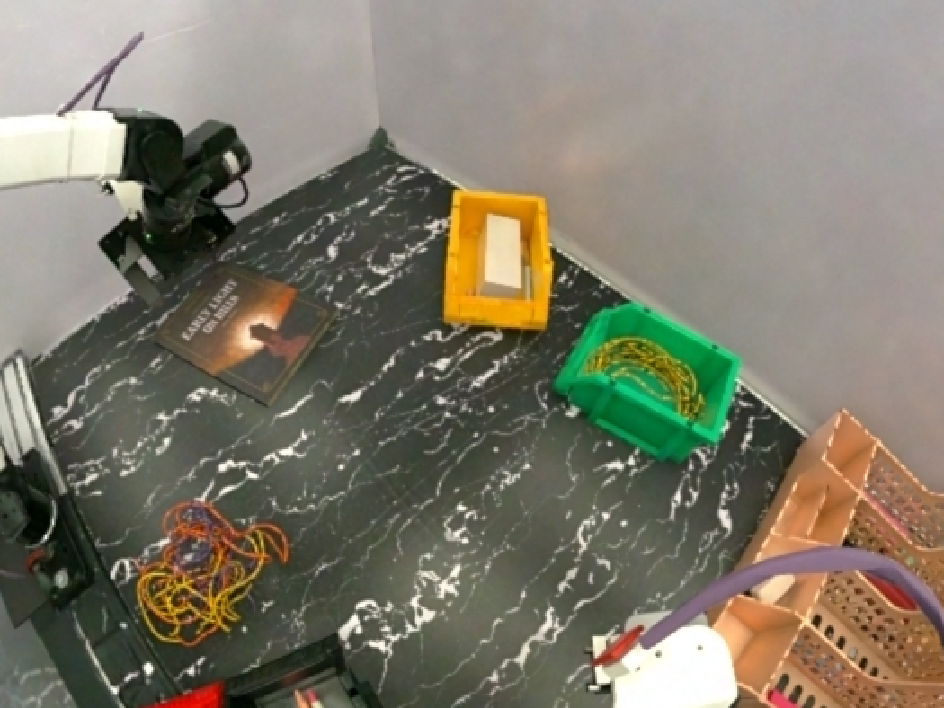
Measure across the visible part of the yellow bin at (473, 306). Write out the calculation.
Actual span ~ 12.4 cm
Edge pixels: (447, 256), (553, 263)
Span in pixels = sqrt((553 - 447)**2 + (263 - 256)**2) = 106 px
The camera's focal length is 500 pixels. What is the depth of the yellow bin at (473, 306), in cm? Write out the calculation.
Distance = focal length * actual span / span in pixels = 500 * 12.4 / 106 = 58.5 cm
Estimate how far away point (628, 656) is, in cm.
14.5
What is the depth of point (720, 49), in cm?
36.6
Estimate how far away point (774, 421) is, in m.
0.538
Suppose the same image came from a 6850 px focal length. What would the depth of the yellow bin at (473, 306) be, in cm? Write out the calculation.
Distance = focal length * actual span / span in pixels = 6850 * 12.4 / 106 = 801.3 cm
